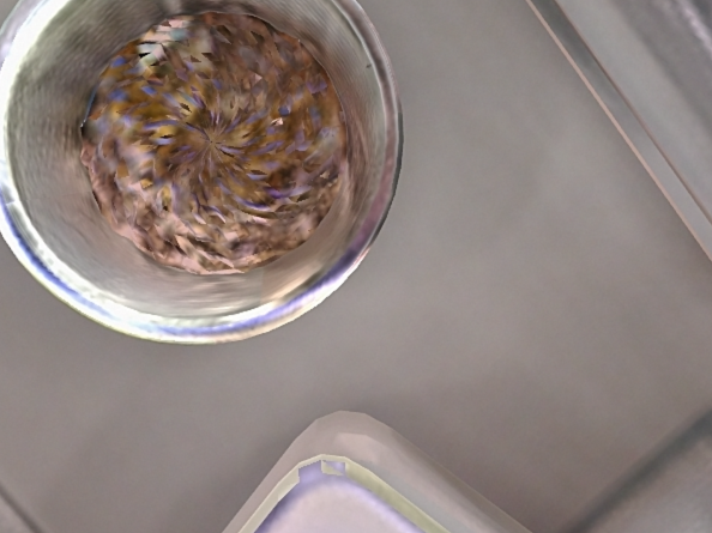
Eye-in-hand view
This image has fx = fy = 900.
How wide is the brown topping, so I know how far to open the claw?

The span of the brown topping from edge to edge is 60 millimeters.

